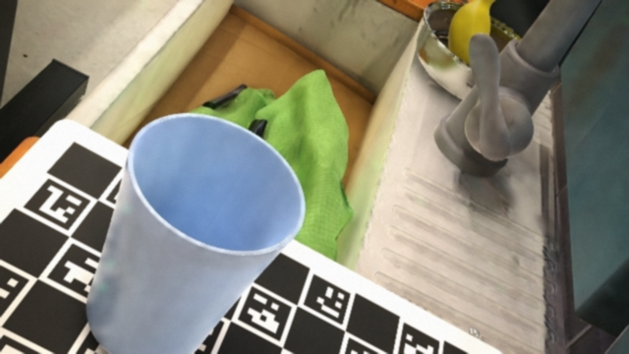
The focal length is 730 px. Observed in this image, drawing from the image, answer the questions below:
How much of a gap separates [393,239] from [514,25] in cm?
28.3

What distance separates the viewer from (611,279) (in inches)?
11.67

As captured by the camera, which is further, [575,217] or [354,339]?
[575,217]

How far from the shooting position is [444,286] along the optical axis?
1.215 feet

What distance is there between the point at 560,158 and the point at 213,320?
0.353 metres

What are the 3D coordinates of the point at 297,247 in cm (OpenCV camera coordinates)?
(-0.7, 2.7, 28.3)

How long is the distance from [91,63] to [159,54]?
2.980ft

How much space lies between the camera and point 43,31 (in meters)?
1.292

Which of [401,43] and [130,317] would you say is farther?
[401,43]

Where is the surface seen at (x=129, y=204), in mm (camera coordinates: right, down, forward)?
(-46, 7, 179)

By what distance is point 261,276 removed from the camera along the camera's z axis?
26.5 centimetres

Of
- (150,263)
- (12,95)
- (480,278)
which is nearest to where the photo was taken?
(150,263)

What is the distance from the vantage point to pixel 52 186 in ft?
0.821

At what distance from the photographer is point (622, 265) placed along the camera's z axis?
291 millimetres

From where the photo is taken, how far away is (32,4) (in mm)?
1334

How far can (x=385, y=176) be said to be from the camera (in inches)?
16.27

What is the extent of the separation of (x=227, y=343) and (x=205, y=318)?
0.134 feet
